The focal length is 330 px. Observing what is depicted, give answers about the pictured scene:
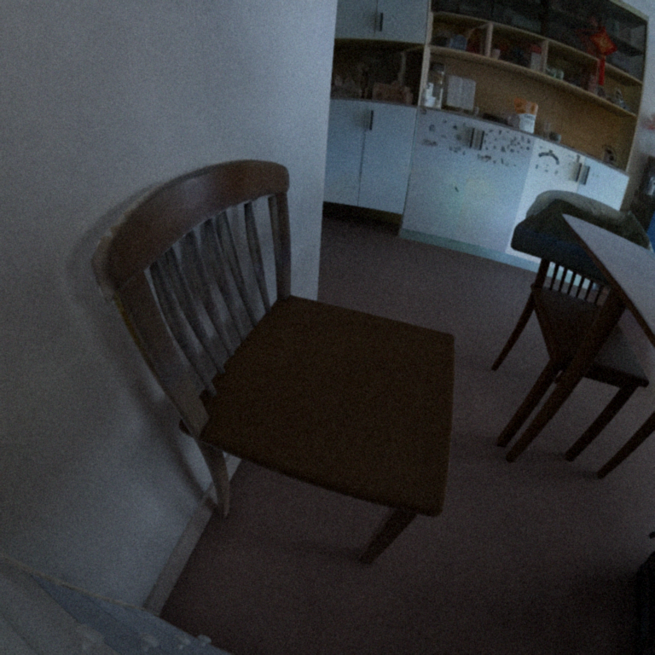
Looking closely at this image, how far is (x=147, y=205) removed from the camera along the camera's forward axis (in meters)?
0.31

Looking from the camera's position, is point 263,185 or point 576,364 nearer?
point 263,185

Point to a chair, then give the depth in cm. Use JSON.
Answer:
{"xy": [309, 371], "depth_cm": 55.7}

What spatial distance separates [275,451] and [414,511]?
0.21 m

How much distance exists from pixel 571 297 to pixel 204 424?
117.4 centimetres

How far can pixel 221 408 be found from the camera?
0.48 metres

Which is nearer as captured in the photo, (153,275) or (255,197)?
(153,275)

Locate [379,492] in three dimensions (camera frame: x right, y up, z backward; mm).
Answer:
(69, -217, -387)

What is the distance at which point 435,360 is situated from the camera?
0.60 meters

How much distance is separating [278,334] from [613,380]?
920mm

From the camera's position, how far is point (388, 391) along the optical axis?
533 mm

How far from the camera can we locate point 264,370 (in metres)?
0.55

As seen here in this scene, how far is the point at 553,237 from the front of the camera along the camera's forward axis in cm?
82.4

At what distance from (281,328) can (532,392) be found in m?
0.73

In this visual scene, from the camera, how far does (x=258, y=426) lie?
1.507 feet

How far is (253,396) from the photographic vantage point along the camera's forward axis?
50.4cm

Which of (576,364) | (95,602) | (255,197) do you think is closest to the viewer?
(95,602)

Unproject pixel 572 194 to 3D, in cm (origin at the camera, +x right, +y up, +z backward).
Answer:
(78.1, 42.5, -77.2)
